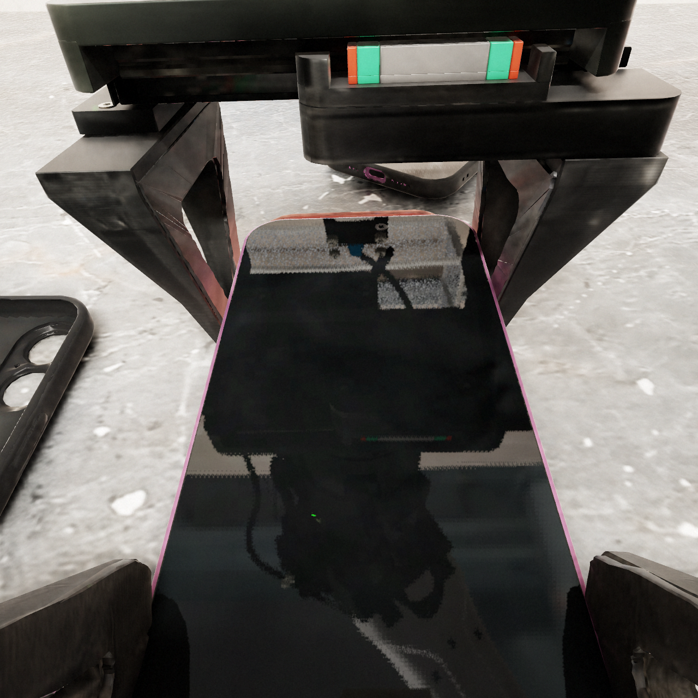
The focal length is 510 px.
How far is point column 330, row 451 from the black phone case seen at column 452, row 184? Answer in centimetres. Number only.
17.1
So is the black phone case seen at column 452, row 184 further from the camera than 40 cm, would you say? (yes/no)
no
Checking: how far is point column 647, row 581 from my camera right now? Answer in centimetres. Number only.
6.3
For this image, is point column 350, row 650 less than 3 cm away from the camera? (yes/no)
no
distance from camera to point column 468, row 411? Answer in centimetres. Number only.
10.7
What is the direct line distance between point column 599, row 295 and point column 350, row 650? Answer in centimetres. Number only.
16.2
